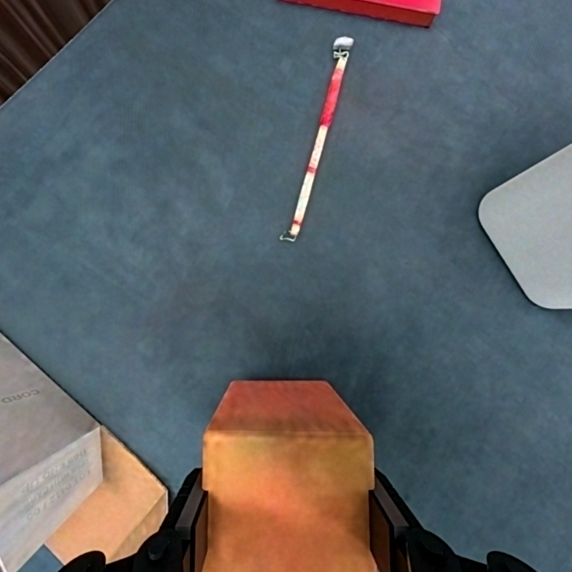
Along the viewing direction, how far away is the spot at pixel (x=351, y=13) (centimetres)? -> 25.2 centimetres
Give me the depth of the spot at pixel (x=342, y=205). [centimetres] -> 21.3 centimetres
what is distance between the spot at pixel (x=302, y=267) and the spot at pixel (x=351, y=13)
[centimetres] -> 27.4 centimetres
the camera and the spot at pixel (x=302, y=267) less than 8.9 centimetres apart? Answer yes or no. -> no
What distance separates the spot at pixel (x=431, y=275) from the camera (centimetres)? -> 21.0 centimetres
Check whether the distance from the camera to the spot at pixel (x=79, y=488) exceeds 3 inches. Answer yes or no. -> yes
